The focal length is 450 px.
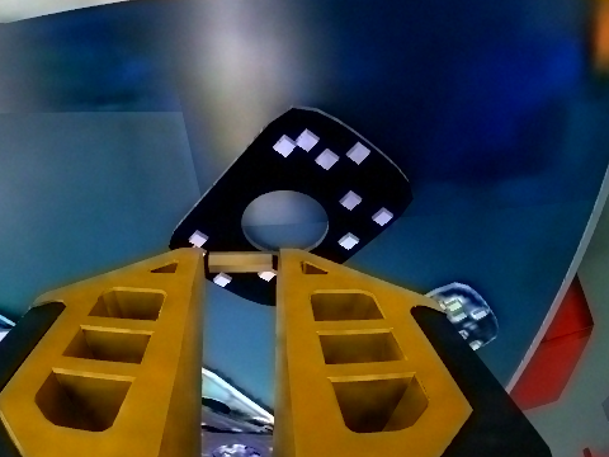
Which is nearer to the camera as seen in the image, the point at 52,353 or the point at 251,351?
the point at 52,353

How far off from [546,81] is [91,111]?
0.351ft

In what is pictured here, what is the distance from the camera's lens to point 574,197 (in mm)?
114

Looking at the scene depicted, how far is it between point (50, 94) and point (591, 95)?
13.2 centimetres

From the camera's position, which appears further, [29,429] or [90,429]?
[90,429]

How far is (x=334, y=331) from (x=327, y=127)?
0.160ft

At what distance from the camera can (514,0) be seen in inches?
3.13

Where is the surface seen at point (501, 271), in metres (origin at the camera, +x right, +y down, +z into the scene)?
(0.062, 0.015, 0.133)

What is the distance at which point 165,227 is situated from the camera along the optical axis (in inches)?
4.65

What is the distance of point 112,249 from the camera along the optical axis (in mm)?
124

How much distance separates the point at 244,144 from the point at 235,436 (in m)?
0.14

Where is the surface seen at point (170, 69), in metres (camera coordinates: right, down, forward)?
(-0.028, -0.034, 0.088)

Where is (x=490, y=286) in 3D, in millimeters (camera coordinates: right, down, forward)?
(60, 20, 137)

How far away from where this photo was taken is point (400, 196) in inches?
4.29

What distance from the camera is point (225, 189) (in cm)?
10.7

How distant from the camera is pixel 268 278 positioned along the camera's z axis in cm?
12.6

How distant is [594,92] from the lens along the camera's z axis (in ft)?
0.31

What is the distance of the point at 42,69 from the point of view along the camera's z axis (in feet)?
0.28

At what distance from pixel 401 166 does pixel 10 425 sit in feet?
0.31

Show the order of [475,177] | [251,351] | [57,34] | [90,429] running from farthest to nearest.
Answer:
[251,351] > [475,177] > [57,34] > [90,429]

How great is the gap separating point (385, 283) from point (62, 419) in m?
0.06

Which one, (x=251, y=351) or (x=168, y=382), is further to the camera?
(x=251, y=351)

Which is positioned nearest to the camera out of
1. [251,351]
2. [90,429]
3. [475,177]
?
[90,429]
